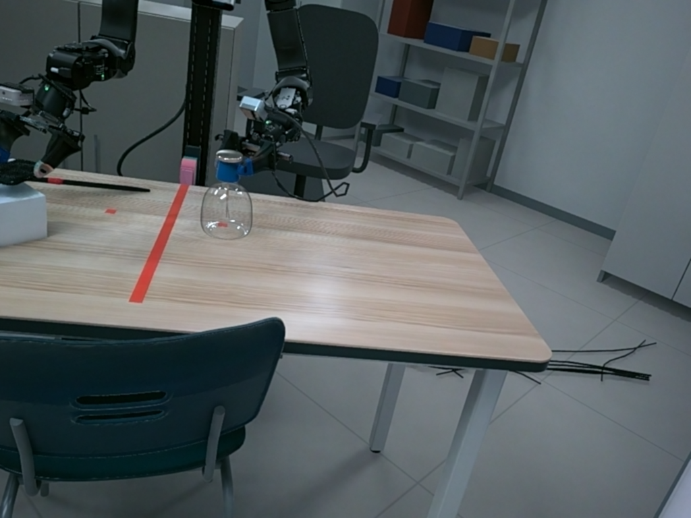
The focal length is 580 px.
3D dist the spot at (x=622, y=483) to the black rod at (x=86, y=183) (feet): 5.6
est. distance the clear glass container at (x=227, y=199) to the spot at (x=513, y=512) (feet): 3.8
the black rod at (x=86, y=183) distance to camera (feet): 3.9
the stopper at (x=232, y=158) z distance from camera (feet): 3.3
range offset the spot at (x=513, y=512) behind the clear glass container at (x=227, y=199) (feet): 1.8
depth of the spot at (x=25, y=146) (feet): 6.1
